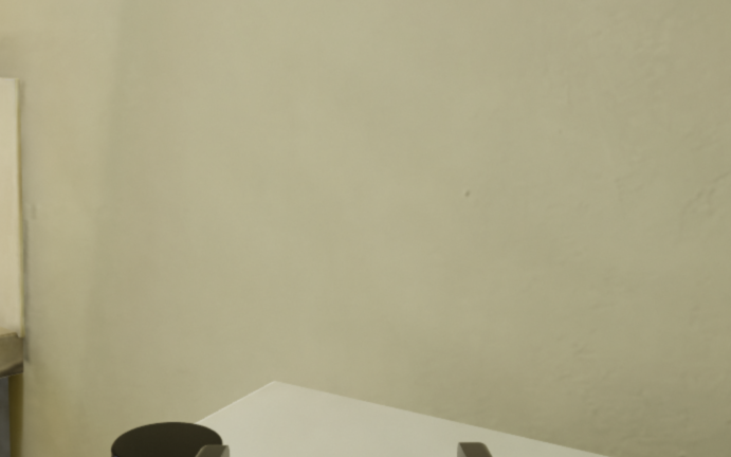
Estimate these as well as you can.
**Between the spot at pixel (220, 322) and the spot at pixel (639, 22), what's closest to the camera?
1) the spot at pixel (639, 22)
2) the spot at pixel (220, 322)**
1

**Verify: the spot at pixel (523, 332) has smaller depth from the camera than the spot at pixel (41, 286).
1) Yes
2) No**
1

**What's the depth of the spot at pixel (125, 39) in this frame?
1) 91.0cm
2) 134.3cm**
1

